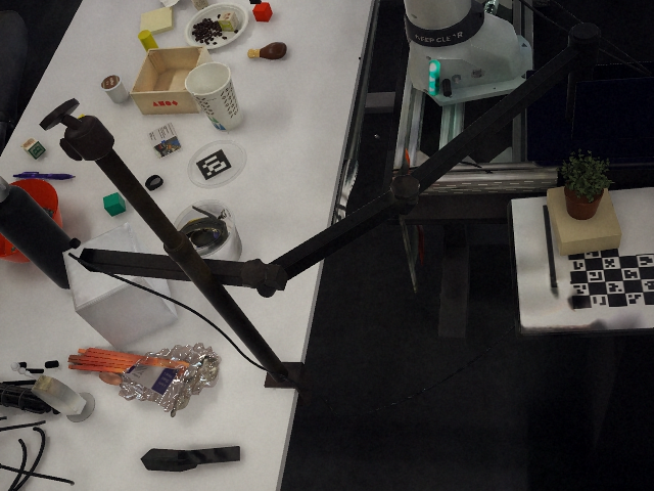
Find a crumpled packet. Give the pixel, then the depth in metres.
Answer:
(162,374), 1.051 metres

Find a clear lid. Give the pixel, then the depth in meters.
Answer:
(211, 170), 1.298 meters

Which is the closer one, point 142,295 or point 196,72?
point 142,295

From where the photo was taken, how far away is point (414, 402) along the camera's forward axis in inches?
69.68

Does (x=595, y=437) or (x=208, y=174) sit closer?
(x=208, y=174)

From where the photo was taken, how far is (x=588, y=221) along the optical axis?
1012 mm

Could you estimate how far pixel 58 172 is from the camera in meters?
1.398

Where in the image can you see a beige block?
[601,223]

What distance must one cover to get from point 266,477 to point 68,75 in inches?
42.07

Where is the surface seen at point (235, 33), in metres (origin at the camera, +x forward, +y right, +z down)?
(1.510, -0.201, -0.465)

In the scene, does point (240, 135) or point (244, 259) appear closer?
point (244, 259)

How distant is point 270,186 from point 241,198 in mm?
56

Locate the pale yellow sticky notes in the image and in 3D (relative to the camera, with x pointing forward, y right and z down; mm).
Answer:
[155, 18], at (1594, -397, -524)

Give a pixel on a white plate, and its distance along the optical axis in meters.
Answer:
(239, 9), 1.537 meters

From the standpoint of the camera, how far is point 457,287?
1660 mm

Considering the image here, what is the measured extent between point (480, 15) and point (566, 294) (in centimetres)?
49.7

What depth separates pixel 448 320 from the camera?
5.312 ft

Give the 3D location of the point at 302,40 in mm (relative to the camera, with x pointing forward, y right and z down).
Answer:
(1450, -51, -432)

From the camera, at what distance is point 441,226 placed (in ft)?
6.714

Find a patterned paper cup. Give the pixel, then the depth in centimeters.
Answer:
(213,84), 133.2 centimeters

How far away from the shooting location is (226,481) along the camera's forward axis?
37.91 inches

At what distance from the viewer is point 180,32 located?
61.61 inches

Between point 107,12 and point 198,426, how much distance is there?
111.6cm
